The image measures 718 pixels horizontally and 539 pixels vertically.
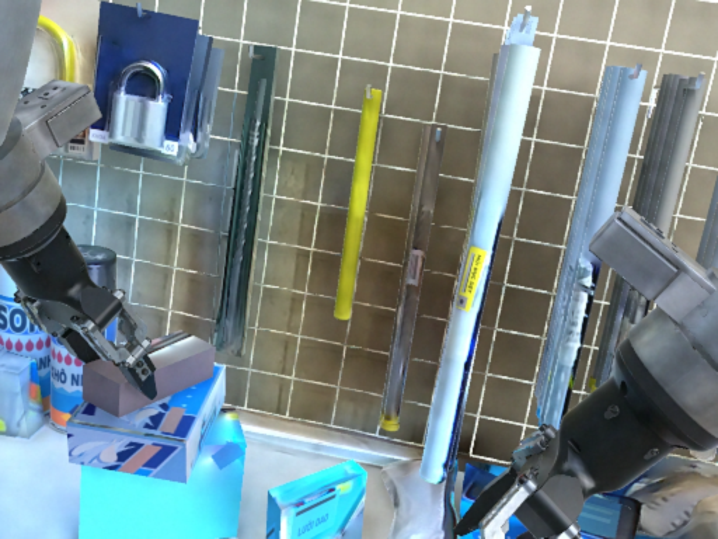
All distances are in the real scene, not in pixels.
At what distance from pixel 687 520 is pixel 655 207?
0.302 m

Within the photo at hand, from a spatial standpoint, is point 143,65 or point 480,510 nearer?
point 480,510

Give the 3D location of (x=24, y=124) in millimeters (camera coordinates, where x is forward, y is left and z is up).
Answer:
(514, 214, 93)

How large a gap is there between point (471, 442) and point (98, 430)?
1.407 feet

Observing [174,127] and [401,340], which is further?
[401,340]

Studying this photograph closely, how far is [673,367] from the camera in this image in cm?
39.2

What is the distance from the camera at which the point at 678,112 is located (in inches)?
26.69

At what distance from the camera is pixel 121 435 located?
2.110 ft

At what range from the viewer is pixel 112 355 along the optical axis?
1.921 feet

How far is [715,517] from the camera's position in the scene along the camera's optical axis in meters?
0.720

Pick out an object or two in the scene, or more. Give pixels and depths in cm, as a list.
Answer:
- padlock [161,66]: 73.0 cm
- long dark strip [258,117]: 82.5 cm
- tube [515,75]: 60.4 cm
- blue box [166,426]: 66.1 cm

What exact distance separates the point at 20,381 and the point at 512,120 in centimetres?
56.9

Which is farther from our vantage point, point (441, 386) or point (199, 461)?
point (199, 461)

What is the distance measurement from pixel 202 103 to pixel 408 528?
1.473 feet

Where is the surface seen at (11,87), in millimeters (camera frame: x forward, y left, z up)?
(234, 101, 53)

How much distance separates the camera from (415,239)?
80.7cm

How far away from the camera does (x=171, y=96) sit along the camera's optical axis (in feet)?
2.423

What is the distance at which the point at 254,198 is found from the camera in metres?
0.843
